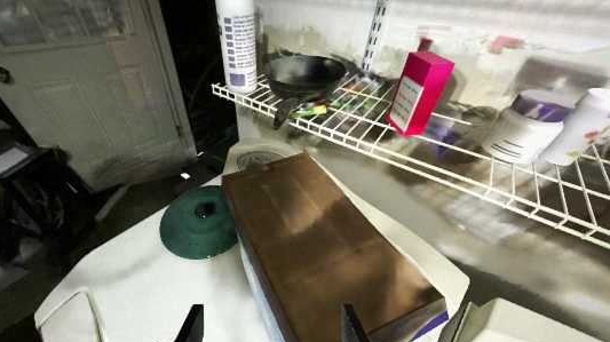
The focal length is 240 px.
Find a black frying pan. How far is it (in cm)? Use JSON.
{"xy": [313, 71], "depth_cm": 63.7}
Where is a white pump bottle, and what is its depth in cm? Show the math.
Position in the image: (238, 56)
Endpoints: (216, 10), (253, 7)
Apparent size = √((253 − 216)² + (10 − 7)²) = 37 px
Actual size ≈ 7.7 cm
Distance = focal length × actual size / apparent size = 240 × 7.7 / 37 = 49.9 cm
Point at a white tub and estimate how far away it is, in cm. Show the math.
Position in the image: (524, 132)
Endpoints: (512, 163), (527, 117)
Apparent size = √((527 − 512)² + (163 − 117)²) = 48 px
Actual size ≈ 7.6 cm
Distance = focal length × actual size / apparent size = 240 × 7.6 / 48 = 38.0 cm
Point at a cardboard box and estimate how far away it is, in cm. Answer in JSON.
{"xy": [321, 253], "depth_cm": 27.5}
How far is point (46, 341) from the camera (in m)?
0.520
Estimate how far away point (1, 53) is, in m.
1.265
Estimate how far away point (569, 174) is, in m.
0.504
